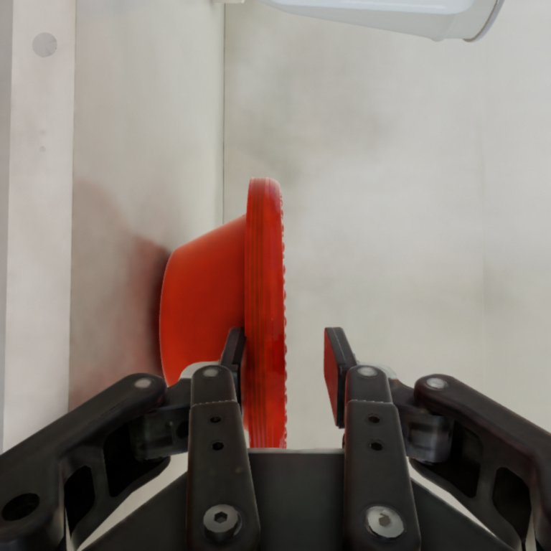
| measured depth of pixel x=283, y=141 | 16.4 inches |
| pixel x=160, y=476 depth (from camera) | 8.2 inches |
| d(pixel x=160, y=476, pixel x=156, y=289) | 3.7 inches |
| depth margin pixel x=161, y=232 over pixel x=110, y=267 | 2.4 inches |
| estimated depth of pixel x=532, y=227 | 16.2 inches |
